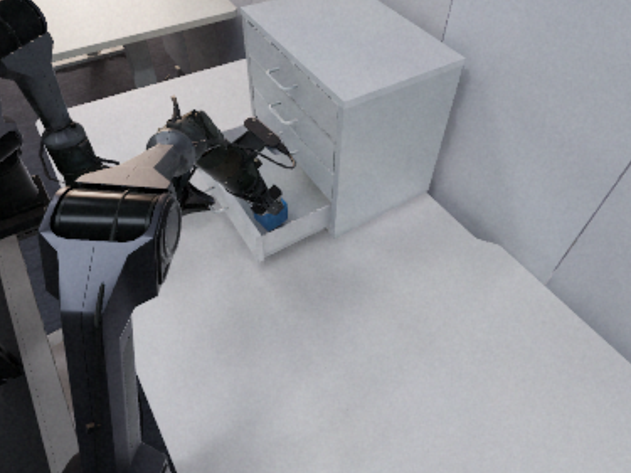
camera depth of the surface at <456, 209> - 103.9 centimeters
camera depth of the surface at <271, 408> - 75.7 centimeters
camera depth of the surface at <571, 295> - 86.2 centimeters
